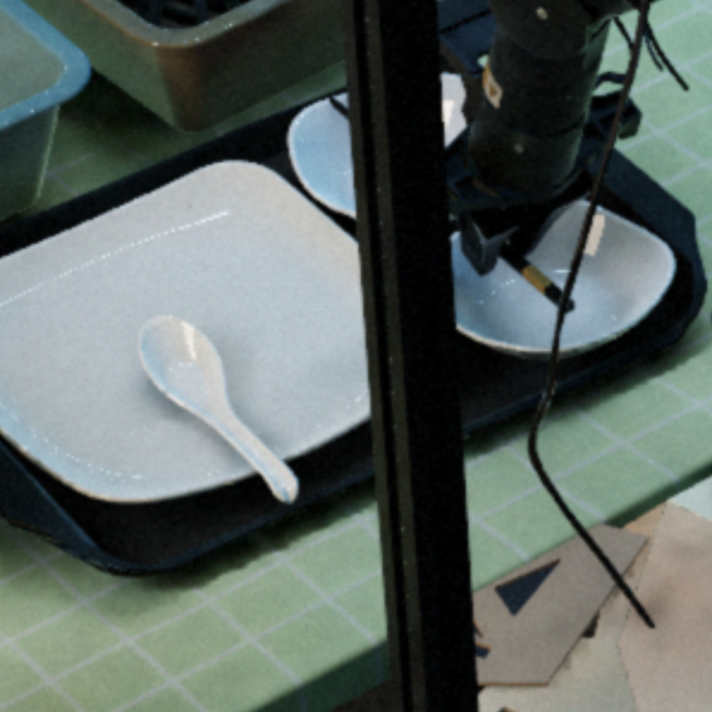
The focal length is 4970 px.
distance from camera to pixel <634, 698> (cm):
248
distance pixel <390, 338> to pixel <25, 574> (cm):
43
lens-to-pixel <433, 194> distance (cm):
216
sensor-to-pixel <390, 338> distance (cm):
220
